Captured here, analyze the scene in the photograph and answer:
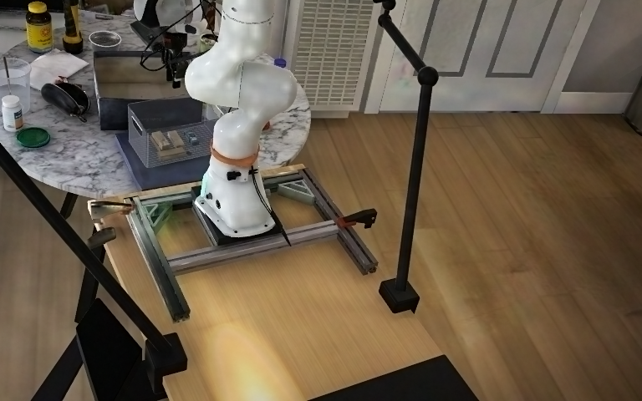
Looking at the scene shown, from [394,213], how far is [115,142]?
1.51 metres

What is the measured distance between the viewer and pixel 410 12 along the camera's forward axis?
3.62 meters

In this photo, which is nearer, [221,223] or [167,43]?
[221,223]

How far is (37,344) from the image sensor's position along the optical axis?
2491 mm

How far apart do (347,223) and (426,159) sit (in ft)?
6.13

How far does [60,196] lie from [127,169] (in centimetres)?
110.3

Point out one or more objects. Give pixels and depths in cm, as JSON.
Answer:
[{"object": "black case", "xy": [62, 96], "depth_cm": 220.0}, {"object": "white pill bottle", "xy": [12, 120], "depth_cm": 212.2}, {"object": "yellow jar", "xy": [41, 32], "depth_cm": 243.9}]

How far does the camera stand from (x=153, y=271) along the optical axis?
5.604 ft

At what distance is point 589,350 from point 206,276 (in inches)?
70.14

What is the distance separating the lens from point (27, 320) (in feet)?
8.40

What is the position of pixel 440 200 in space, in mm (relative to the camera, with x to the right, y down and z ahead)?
(559, 2, 3472)

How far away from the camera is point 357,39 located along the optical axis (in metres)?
3.45

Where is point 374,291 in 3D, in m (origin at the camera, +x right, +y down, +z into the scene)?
(0.133, 0.223, 1.821)

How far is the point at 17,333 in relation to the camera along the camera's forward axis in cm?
251.1

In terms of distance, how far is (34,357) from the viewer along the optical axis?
2449 mm

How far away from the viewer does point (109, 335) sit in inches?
66.78

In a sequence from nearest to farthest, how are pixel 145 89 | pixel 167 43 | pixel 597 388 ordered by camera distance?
pixel 167 43, pixel 145 89, pixel 597 388

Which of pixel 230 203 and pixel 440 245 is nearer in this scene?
pixel 230 203
